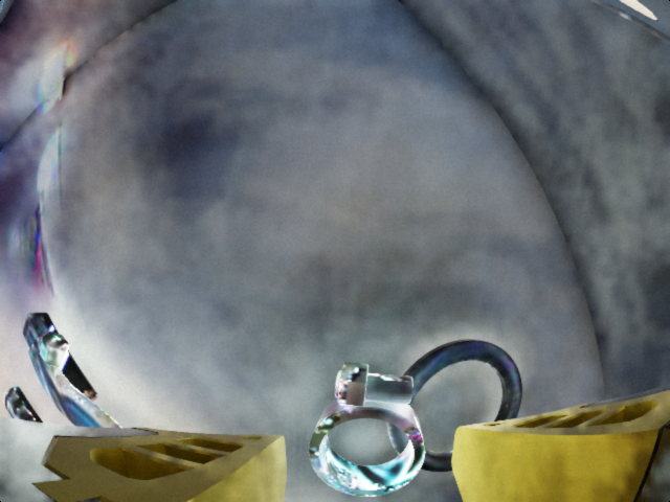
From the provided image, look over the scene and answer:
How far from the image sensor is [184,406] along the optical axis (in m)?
0.077

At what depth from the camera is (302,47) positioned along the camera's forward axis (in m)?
0.092

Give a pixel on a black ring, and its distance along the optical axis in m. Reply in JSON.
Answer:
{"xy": [467, 350], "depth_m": 0.075}

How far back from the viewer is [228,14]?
96 mm

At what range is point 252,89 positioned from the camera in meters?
0.090

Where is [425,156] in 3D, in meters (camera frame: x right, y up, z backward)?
(0.029, 0.031, -0.087)

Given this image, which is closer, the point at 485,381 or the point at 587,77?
the point at 587,77

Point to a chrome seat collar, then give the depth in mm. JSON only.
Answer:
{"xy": [377, 390], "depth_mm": 65}

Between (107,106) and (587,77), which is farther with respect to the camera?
(107,106)

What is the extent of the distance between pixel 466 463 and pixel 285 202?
89 mm

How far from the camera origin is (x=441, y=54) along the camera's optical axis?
0.304ft

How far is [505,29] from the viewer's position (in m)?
0.062

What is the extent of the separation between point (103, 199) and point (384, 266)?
10.7 centimetres

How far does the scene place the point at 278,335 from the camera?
0.080 meters

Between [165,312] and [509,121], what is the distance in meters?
0.137

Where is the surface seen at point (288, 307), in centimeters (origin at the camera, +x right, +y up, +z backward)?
(-1.3, -1.6, -8.1)

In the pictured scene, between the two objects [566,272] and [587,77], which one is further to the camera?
[566,272]

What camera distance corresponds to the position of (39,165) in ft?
0.288

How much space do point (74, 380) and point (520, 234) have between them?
16.8 cm

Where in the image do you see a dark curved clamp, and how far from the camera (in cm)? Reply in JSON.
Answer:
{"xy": [54, 348], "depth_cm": 5.8}
